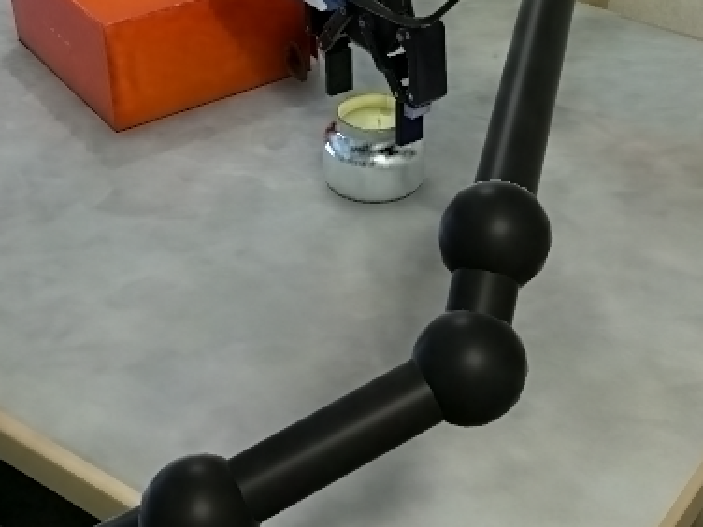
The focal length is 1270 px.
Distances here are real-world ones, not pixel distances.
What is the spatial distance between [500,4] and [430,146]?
0.287 m

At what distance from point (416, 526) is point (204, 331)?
0.220 meters

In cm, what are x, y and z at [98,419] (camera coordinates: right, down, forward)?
(-15.6, 9.6, 79.9)

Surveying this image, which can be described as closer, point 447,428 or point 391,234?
point 447,428

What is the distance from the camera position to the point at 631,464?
2.495 feet

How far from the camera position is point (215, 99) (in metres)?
1.116

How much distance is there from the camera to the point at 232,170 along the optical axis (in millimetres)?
1026

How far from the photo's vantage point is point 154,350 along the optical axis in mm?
851

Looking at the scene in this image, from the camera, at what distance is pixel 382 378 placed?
1.237 feet

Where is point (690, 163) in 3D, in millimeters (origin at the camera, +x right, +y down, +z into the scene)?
(279, -82, 1030)

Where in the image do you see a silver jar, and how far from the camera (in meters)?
(369,116), 1.002 meters

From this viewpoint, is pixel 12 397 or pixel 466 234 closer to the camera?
pixel 466 234

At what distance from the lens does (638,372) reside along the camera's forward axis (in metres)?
0.826

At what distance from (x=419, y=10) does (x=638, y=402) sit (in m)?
0.585

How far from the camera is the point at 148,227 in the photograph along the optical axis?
96.4 cm

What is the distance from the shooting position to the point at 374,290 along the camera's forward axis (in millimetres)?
899

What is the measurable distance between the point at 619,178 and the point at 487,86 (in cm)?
18.0

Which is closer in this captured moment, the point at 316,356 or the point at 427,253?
the point at 316,356
